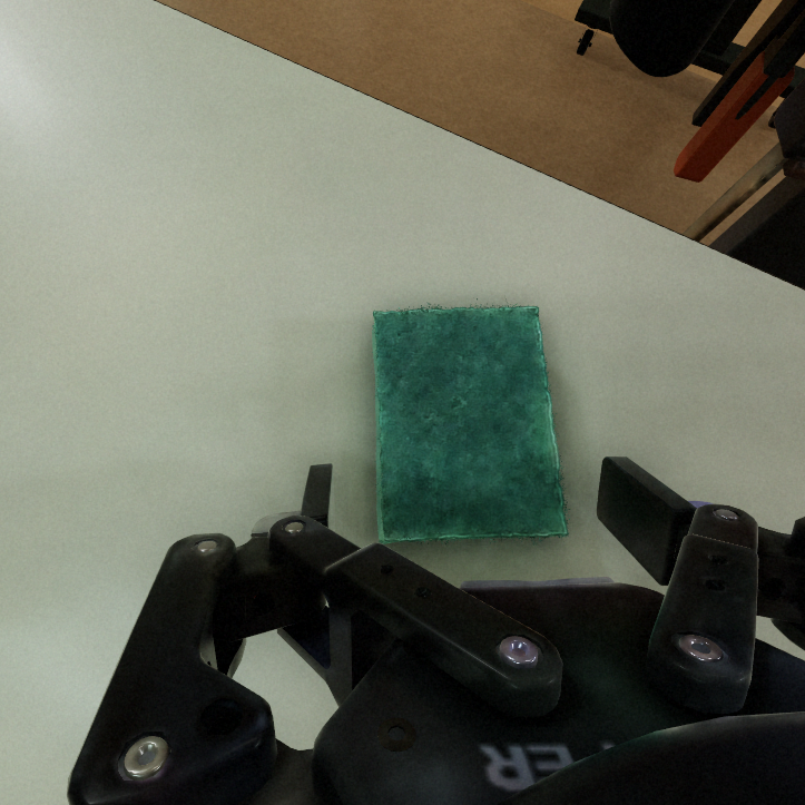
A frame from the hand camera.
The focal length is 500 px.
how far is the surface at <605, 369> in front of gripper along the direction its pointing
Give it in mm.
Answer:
~32 millimetres
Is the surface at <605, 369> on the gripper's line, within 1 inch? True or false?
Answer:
false
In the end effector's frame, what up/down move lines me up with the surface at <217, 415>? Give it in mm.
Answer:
up: 14 millimetres
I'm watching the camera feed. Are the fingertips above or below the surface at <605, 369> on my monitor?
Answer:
below
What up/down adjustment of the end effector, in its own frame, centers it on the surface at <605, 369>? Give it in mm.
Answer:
up: 29 millimetres
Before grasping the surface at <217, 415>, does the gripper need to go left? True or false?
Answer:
true
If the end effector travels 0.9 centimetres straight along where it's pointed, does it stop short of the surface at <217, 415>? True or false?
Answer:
true
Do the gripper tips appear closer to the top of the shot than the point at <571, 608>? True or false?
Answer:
true
